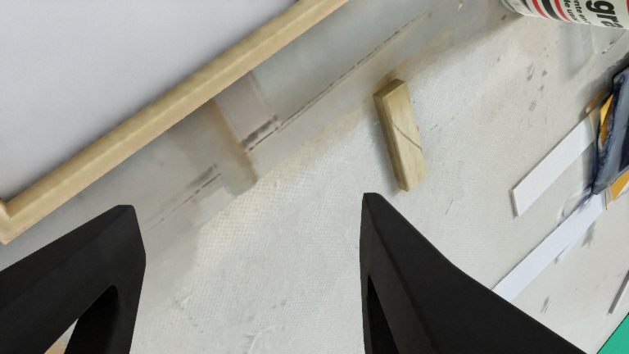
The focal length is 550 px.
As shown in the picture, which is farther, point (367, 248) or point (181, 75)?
point (181, 75)

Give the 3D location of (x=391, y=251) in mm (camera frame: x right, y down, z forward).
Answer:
(10, 9, 68)

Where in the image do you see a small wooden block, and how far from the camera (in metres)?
(410, 157), 0.264 metres

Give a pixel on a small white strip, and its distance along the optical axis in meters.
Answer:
(536,184), 0.352 meters

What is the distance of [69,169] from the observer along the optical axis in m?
0.163

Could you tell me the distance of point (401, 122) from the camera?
0.825 ft

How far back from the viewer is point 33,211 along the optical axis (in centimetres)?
15.7

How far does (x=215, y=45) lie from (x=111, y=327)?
0.116 metres

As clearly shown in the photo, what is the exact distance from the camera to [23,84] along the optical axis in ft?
0.503

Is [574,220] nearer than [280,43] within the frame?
No

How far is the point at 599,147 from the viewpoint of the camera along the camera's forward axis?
1.224ft

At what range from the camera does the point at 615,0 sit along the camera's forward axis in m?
0.224

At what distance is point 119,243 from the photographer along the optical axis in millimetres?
91

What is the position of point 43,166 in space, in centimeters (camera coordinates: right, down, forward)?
(-8.1, -0.3, 16.4)

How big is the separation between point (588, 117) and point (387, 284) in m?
0.344

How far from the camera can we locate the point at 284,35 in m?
0.186

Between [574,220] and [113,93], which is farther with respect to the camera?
[574,220]

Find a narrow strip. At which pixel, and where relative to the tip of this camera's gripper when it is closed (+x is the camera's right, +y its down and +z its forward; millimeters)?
(619, 298), offset (297, 104, 409)
